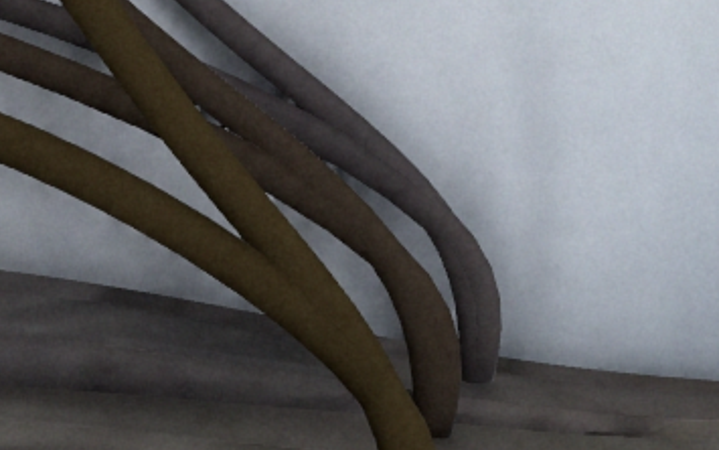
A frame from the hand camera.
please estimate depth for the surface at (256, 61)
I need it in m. 0.229
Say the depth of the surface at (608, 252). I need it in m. 0.255
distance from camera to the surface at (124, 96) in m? 0.200
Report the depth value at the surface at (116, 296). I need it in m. 0.239
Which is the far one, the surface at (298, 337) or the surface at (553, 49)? surface at (553, 49)
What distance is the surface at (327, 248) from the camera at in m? 0.248
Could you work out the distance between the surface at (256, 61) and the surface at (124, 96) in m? 0.038
